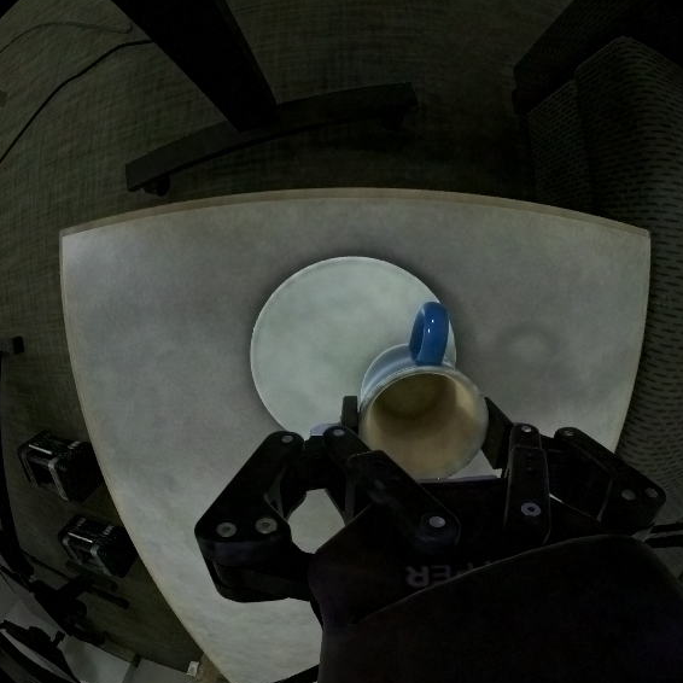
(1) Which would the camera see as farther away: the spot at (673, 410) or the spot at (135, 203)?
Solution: spot at (135, 203)
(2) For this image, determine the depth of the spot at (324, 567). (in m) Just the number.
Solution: 0.060
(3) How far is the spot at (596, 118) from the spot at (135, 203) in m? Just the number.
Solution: 0.911
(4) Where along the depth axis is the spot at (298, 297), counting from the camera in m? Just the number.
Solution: 0.212
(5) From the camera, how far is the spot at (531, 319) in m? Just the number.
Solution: 0.220
